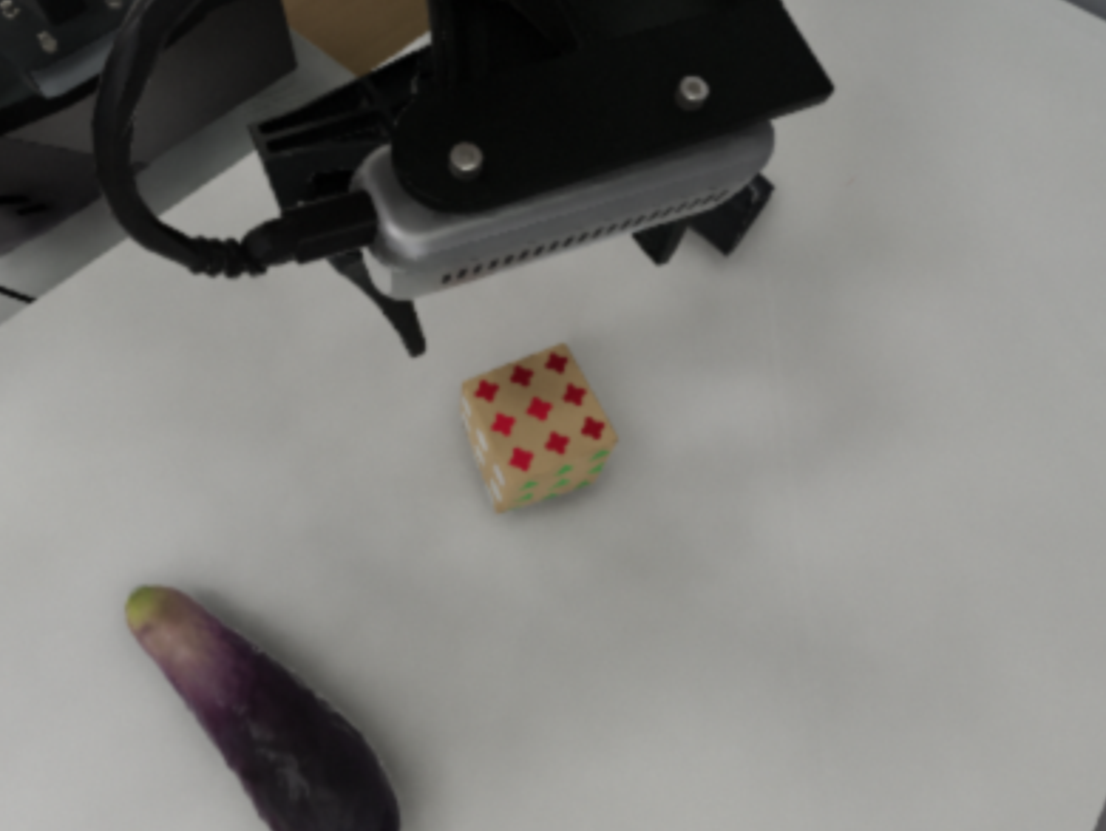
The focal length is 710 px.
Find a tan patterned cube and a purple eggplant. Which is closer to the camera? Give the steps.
Tan patterned cube: at (537, 415), depth ≈ 32.8 cm
Purple eggplant: at (222, 676), depth ≈ 28.8 cm
Comparison: 28.8 < 32.8
Closer to the camera: purple eggplant
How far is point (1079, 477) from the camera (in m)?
0.39
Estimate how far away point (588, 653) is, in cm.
33.8
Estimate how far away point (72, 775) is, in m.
0.30
